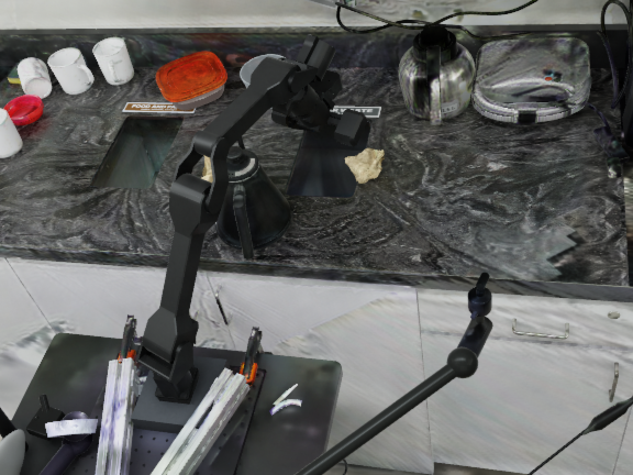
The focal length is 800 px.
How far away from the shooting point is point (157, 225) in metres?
1.62

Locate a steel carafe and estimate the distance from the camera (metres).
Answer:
[433,78], 1.578 metres

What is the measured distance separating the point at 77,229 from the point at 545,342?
966mm

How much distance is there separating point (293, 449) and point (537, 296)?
0.51 metres

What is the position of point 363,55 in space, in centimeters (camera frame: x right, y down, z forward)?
(10.8, -42.0, 184.8)

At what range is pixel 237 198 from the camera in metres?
1.43

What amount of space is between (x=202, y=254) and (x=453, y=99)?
606 millimetres

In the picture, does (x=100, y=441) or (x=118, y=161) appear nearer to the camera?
(x=100, y=441)

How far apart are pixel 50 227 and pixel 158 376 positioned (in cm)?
48.9

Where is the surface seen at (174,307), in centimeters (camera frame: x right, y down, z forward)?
(-23.5, 11.5, 131.9)

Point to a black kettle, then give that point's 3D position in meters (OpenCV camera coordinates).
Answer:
[259,225], at (-0.106, -0.022, 1.501)

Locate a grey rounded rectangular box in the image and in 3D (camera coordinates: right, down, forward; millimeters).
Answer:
(528,84), at (424, -308, 1607)

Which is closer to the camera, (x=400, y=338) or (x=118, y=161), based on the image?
(x=400, y=338)

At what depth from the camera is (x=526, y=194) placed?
60.25 inches

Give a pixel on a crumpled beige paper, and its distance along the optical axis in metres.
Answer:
(363,165), 1.617 metres

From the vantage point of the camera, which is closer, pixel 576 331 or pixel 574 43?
pixel 576 331

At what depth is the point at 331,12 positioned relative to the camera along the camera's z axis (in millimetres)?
1805

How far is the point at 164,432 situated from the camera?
142.9 cm

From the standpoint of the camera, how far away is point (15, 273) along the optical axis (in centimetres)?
175.8

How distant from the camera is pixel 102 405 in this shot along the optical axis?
1489mm

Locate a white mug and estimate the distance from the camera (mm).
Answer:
[70,72], 1918 mm

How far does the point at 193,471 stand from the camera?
4.470 feet
